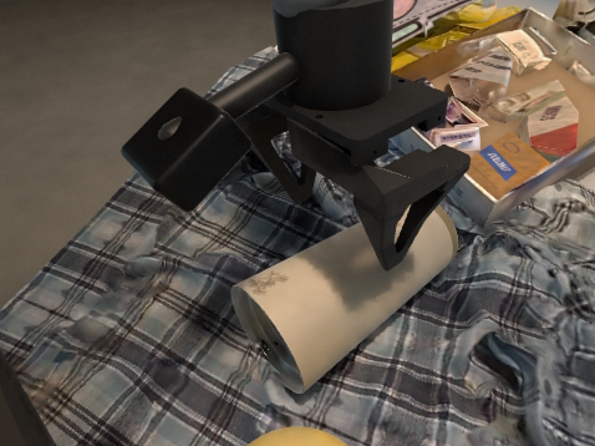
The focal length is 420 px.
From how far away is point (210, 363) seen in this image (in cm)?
32.2

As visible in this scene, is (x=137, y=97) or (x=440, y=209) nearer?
(x=440, y=209)

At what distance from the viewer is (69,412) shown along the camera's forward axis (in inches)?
11.88

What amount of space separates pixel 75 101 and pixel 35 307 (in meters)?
1.711

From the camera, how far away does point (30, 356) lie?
0.322m

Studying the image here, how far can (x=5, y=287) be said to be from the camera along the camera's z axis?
1.226 metres

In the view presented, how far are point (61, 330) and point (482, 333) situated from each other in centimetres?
31.6

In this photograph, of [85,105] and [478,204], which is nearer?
[478,204]

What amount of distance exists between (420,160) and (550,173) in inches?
9.16

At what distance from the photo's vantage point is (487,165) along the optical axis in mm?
376

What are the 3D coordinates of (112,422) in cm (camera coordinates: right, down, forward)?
(-12.5, 13.6, 29.7)

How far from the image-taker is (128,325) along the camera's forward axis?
34.3 cm

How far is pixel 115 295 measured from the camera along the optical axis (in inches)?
14.15

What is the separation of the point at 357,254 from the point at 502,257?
131 mm

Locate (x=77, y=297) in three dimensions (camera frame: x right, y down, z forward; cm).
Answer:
(-17.8, 6.0, 35.6)

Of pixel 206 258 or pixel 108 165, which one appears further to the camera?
pixel 108 165

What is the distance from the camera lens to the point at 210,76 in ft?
6.363

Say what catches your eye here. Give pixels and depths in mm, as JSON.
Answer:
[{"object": "metal tumbler", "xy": [326, 305], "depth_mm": 265}]
